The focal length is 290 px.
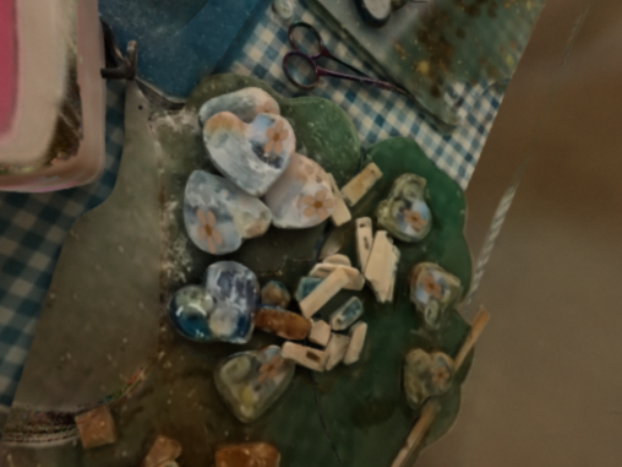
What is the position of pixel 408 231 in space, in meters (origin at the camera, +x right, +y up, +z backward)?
(0.074, 0.003, -0.223)

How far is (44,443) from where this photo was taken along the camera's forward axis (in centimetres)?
14.5

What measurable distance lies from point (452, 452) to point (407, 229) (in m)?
0.309

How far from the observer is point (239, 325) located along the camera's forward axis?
0.172 m

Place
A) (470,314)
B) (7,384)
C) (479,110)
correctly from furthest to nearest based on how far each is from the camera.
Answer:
1. (470,314)
2. (479,110)
3. (7,384)

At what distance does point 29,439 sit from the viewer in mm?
142

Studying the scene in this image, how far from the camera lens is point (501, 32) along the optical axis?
0.870 feet

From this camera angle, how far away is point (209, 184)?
0.521 feet

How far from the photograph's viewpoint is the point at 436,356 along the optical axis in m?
0.241

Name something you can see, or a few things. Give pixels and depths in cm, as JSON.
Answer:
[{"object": "heart", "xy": [254, 172], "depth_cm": 15.8}, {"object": "wooden stick", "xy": [419, 423], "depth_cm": 24.2}]

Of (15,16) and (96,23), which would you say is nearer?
(15,16)

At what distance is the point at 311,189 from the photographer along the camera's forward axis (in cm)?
18.0

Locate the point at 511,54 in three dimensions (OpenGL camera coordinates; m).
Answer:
(0.187, 0.168, -0.271)

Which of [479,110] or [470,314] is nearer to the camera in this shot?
[479,110]

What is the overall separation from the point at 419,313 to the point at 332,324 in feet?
0.255

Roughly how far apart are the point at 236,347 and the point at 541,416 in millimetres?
339

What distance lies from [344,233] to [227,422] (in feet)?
0.470

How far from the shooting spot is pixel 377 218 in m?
0.212
